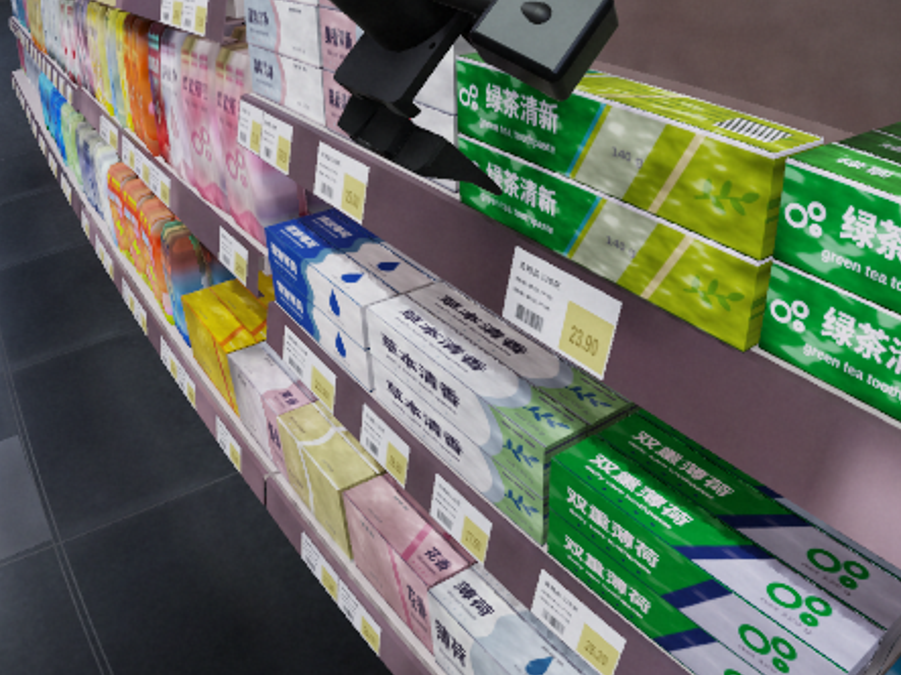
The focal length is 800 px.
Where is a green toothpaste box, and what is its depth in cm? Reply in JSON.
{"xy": [702, 181], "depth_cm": 33.7}
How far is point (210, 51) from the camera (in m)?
0.87
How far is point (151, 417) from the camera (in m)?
1.37
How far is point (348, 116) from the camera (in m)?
0.38
